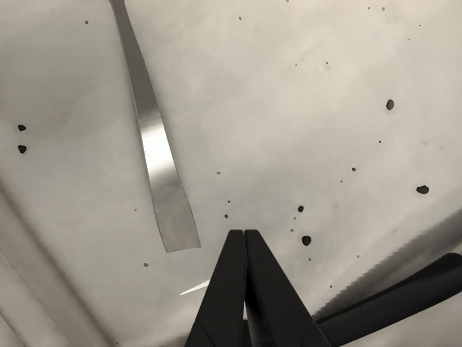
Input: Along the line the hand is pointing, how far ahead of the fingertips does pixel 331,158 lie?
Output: 6.5 cm
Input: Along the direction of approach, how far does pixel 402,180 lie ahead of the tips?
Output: 6.6 cm
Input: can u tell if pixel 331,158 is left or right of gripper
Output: Right
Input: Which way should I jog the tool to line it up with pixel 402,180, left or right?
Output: Right
